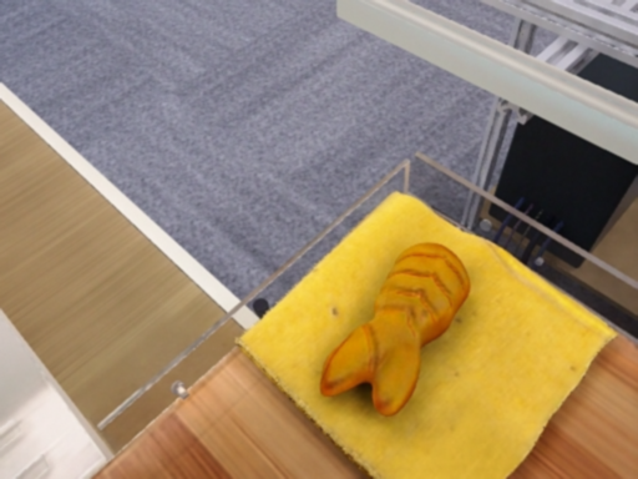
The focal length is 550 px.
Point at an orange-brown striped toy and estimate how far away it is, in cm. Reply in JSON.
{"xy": [400, 314], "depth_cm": 19.4}
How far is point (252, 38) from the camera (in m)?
1.352
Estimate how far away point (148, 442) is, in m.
0.198
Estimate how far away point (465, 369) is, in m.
0.201
